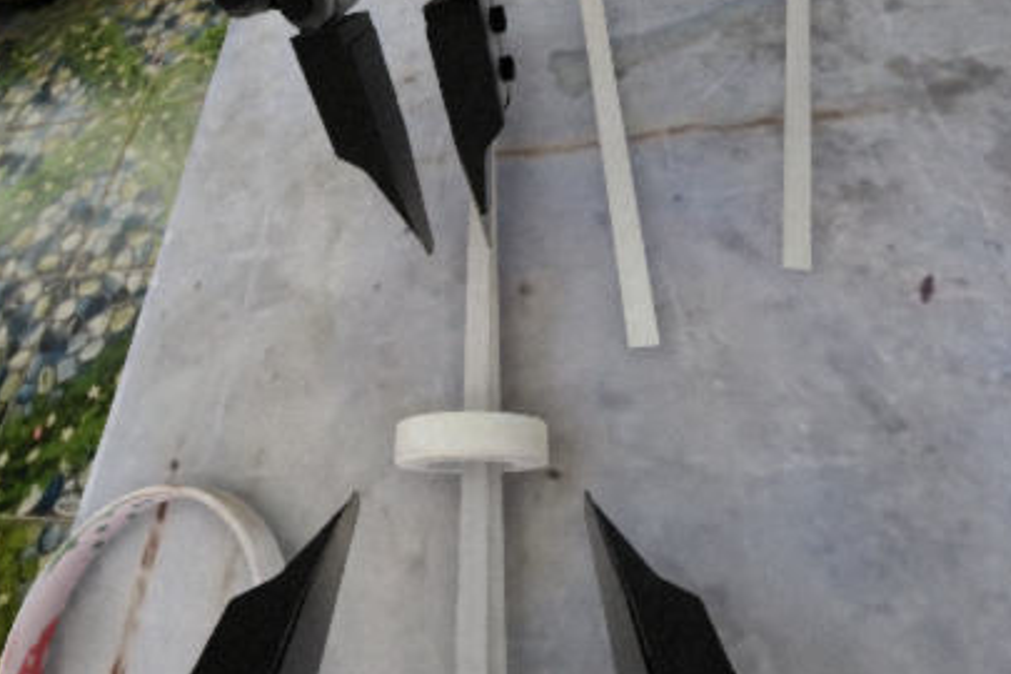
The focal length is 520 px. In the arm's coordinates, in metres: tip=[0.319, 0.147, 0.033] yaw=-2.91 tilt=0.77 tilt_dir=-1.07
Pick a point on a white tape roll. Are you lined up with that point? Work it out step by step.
White tape roll: pixel (522, 438)
Going straight down, the gripper lands at: (496, 503)
Error right in the picture ≈ 0.011 m
Error up in the picture ≈ 0.014 m
Picture right, in the arm's axes = (cos(yaw), sin(yaw)) = (cos(-2.91), sin(-2.91)) = (-0.973, -0.230)
Picture up, in the arm's axes = (-sin(yaw), cos(yaw)) = (0.230, -0.973)
Move = error right · picture right + error up · picture up = 0.011 · (-0.973, -0.230) + 0.014 · (0.230, -0.973) = (-0.007, -0.016) m
Goal = tip + move = (0.319, 0.147) + (-0.007, -0.016) = (0.312, 0.131) m
Length of the move = √((-0.007)² + (-0.016)²) = 0.017 m
Lined up (within 0.02 m)? 0.017 < 0.02, so yes
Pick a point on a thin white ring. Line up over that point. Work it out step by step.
Thin white ring: pixel (258, 545)
Going straight down, the gripper lands at: (496, 503)
Error right in the picture ≈ -0.072 m
Error up in the picture ≈ -0.011 m
Picture right, in the arm's axes = (cos(yaw), sin(yaw)) = (cos(-2.91), sin(-2.91)) = (-0.973, -0.230)
Picture up, in the arm's axes = (-sin(yaw), cos(yaw)) = (0.230, -0.973)
Move = error right · picture right + error up · picture up = -0.072 · (-0.973, -0.230) + (-0.011) · (0.230, -0.973) = (0.068, 0.027) m
Goal = tip + move = (0.319, 0.147) + (0.068, 0.027) = (0.387, 0.174) m
Length of the move = √(0.068² + 0.027²) = 0.073 m
Lined up to begin with (within 0.02 m)? 0.073 ≥ 0.02, so no
